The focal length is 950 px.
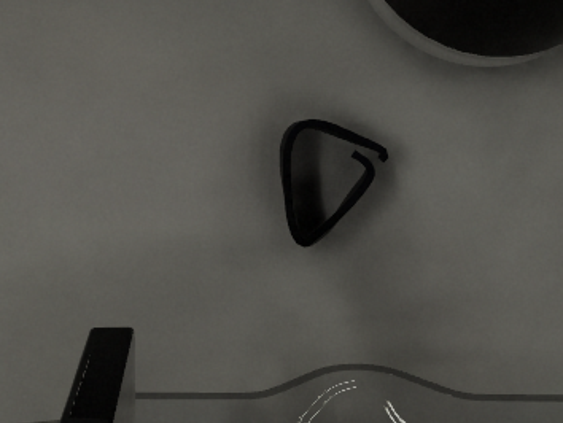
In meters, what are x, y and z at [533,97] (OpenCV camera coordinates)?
(0.067, -0.030, 0.255)

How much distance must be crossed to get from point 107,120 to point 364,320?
0.280 ft

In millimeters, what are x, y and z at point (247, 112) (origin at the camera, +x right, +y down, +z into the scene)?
(-9, -26, 250)

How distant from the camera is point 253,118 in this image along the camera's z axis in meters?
0.250

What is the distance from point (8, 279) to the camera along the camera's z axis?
0.243 meters

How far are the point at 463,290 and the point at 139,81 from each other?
0.101 metres

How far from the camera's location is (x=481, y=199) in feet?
0.829

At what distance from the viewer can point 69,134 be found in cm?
24.6

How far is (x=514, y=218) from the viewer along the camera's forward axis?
9.96 inches

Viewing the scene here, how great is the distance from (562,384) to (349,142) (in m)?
0.083

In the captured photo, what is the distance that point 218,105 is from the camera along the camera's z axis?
0.818 ft

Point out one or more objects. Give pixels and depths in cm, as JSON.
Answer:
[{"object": "black clip", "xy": [361, 185], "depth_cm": 23.7}]

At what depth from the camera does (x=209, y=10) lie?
0.250 m

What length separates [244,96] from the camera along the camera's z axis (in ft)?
0.820

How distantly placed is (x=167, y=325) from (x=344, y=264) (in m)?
0.049
